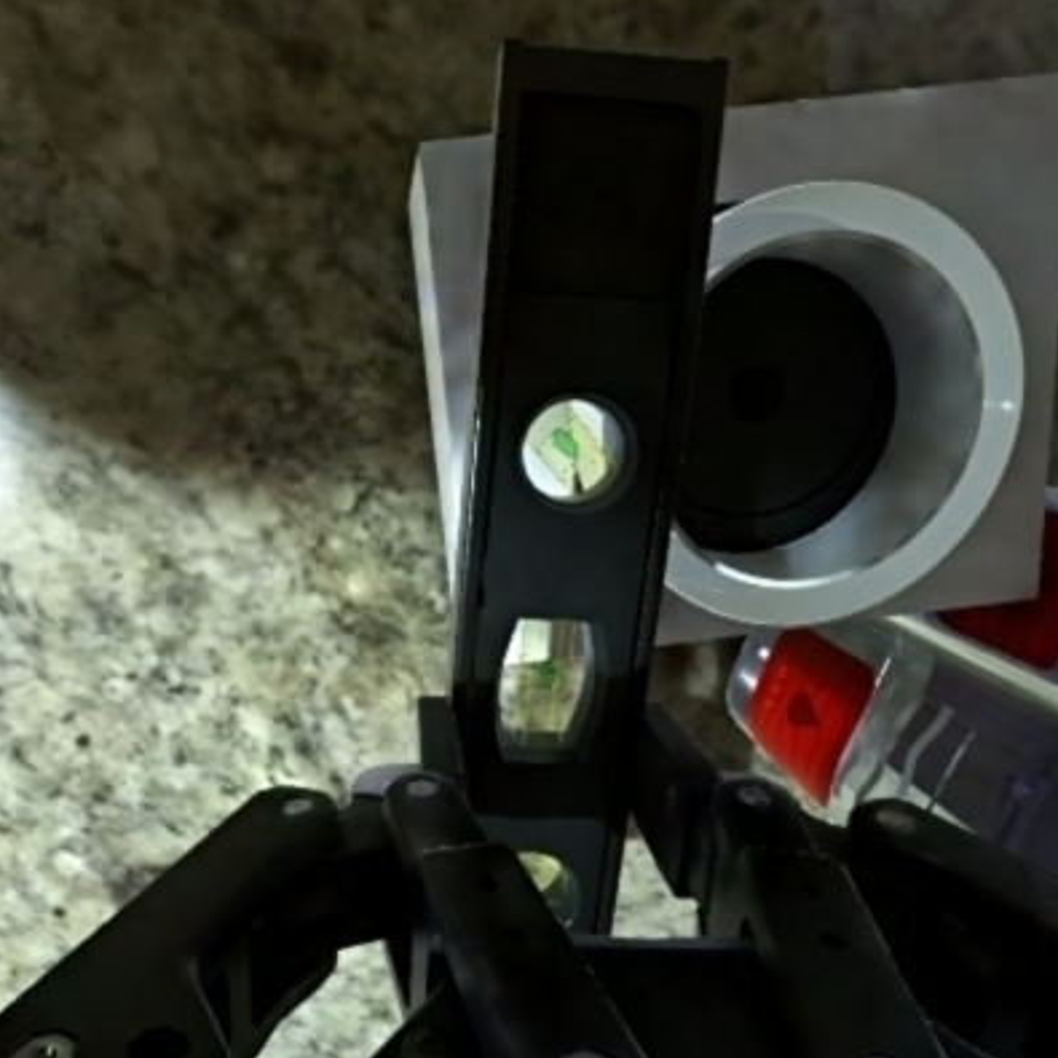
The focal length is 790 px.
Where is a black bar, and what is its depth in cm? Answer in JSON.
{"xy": [590, 148], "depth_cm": 13.7}
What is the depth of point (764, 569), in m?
0.201
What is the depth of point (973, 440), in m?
0.182
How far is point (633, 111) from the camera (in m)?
0.136
